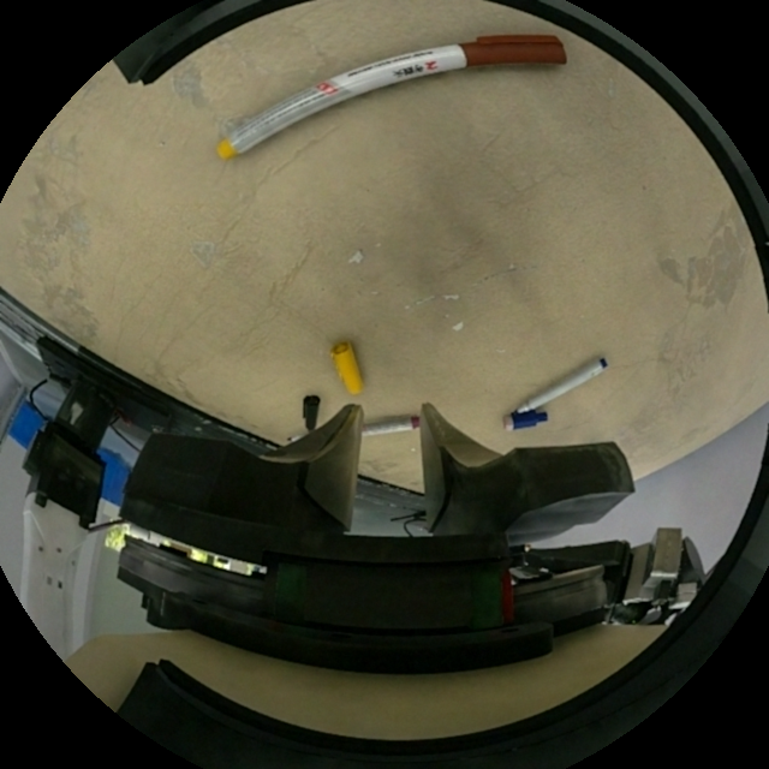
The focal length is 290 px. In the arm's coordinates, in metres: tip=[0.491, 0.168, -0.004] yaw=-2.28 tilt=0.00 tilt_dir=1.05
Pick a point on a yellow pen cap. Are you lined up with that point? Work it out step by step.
Yellow pen cap: at (343, 367)
Spot straight below the gripper: (390, 336)
Error right in the image: about -0.031 m
Error up in the image: about -0.013 m
Image right, in the arm's axes = (cos(yaw), sin(yaw)) = (cos(-2.28), sin(-2.28)) = (-0.651, -0.759)
Image up, in the arm's axes = (-sin(yaw), cos(yaw)) = (0.759, -0.651)
Move = error right * image right + error up * image up = -0.031 * (-0.651, -0.759) + (-0.013) * (0.759, -0.651) = (0.010, 0.032) m
New position = tip + move = (0.491, 0.168) + (0.010, 0.032) = (0.501, 0.200) m
Distance to move = sqrt(0.010^2 + 0.032^2) = 0.034 m
Lined up (within 0.02 m)? 0.034 >= 0.02, so no
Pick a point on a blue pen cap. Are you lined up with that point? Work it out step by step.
Blue pen cap: at (512, 423)
Spot straight below the gripper: (390, 336)
Error right in the image: about 0.099 m
Error up in the image: about -0.085 m
Image right, in the arm's axes = (cos(yaw), sin(yaw)) = (cos(-2.28), sin(-2.28)) = (-0.651, -0.759)
Image up, in the arm's axes = (-sin(yaw), cos(yaw)) = (0.759, -0.651)
Move = error right * image right + error up * image up = 0.099 * (-0.651, -0.759) + (-0.085) * (0.759, -0.651) = (-0.129, -0.020) m
New position = tip + move = (0.491, 0.168) + (-0.129, -0.020) = (0.362, 0.148) m
Distance to move = sqrt((-0.129)^2 + (-0.020)^2) = 0.131 m
Lined up (within 0.02 m)? 0.131 >= 0.02, so no
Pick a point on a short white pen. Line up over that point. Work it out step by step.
Short white pen: at (548, 392)
Spot straight below the gripper: (390, 336)
Error right in the image: about 0.120 m
Error up in the image: about -0.048 m
Image right, in the arm's axes = (cos(yaw), sin(yaw)) = (cos(-2.28), sin(-2.28)) = (-0.651, -0.759)
Image up, in the arm's axes = (-sin(yaw), cos(yaw)) = (0.759, -0.651)
Move = error right * image right + error up * image up = 0.120 * (-0.651, -0.759) + (-0.048) * (0.759, -0.651) = (-0.115, -0.060) m
New position = tip + move = (0.491, 0.168) + (-0.115, -0.060) = (0.376, 0.108) m
Distance to move = sqrt((-0.115)^2 + (-0.060)^2) = 0.130 m
Lined up before the move (within 0.02 m)? 0.130 >= 0.02, so no
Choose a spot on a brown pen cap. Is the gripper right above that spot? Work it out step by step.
Brown pen cap: at (475, 65)
Spot straight below the gripper: (390, 336)
Error right in the image: about 0.034 m
Error up in the image: about 0.144 m
Image right, in the arm's axes = (cos(yaw), sin(yaw)) = (cos(-2.28), sin(-2.28)) = (-0.651, -0.759)
Image up, in the arm's axes = (-sin(yaw), cos(yaw)) = (0.759, -0.651)
Move = error right * image right + error up * image up = 0.034 * (-0.651, -0.759) + 0.144 * (0.759, -0.651) = (0.087, -0.120) m
New position = tip + move = (0.491, 0.168) + (0.087, -0.120) = (0.578, 0.048) m
Distance to move = sqrt(0.087^2 + (-0.120)^2) = 0.148 m
Lined up (within 0.02 m)? 0.148 >= 0.02, so no
